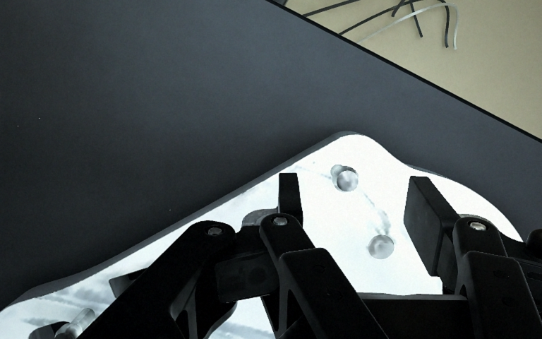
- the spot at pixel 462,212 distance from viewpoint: 21 centimetres.
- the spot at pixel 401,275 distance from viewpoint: 21 centimetres.
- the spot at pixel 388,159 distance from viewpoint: 20 centimetres.
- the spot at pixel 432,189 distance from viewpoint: 15 centimetres.
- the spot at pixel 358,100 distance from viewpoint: 22 centimetres.
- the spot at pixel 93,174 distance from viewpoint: 23 centimetres.
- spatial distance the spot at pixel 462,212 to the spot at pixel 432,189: 7 centimetres.
